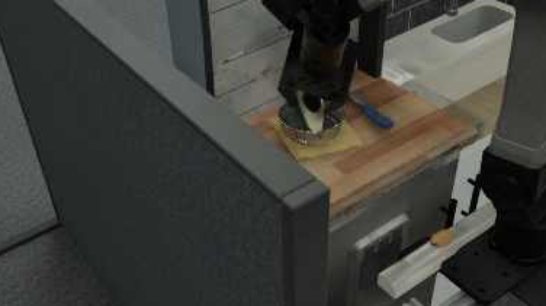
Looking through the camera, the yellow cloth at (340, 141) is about 98.0 cm away.
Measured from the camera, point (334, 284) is 100.9 cm away.
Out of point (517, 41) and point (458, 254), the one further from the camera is point (458, 254).
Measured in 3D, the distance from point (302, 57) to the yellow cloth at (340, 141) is 16.0 cm.
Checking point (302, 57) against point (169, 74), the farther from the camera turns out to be point (302, 57).
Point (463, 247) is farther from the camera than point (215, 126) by 17.6 cm.
